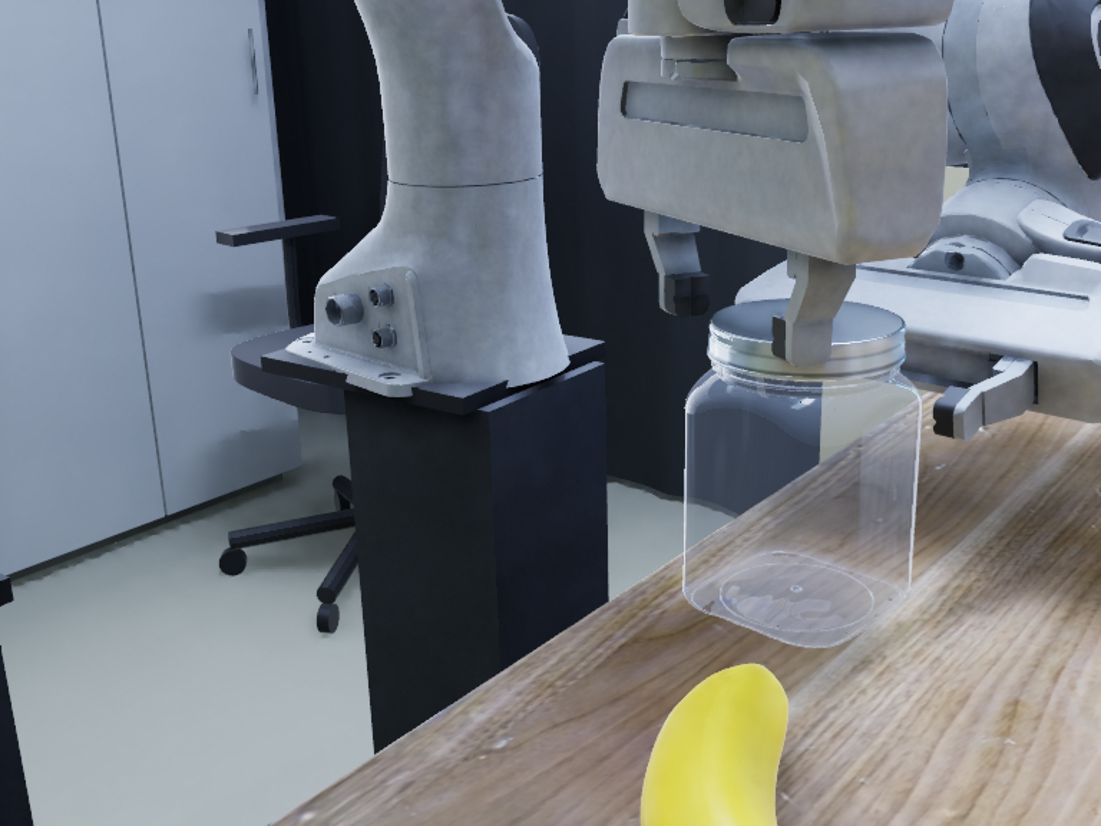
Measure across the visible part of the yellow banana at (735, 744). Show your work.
Physical size ≈ 4.5 cm
Edges: (653, 744), (783, 744)
Apparent size = 783 − 653 = 130 px
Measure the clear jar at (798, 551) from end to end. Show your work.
Physical size ≈ 11.2 cm
Edges: (796, 645), (804, 381)
Apparent size = √((804 − 796)² + (645 − 381)²) = 264 px
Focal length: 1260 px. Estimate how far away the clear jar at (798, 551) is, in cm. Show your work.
Distance = focal length × physical size / apparent size = 1260 × 11.2 / 264 = 53.5 cm
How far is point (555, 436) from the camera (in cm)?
92.6
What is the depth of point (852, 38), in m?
0.42
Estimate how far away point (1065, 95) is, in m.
0.63
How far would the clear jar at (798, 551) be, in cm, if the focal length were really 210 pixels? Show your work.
Distance = focal length × physical size / apparent size = 210 × 11.2 / 264 = 8.9 cm
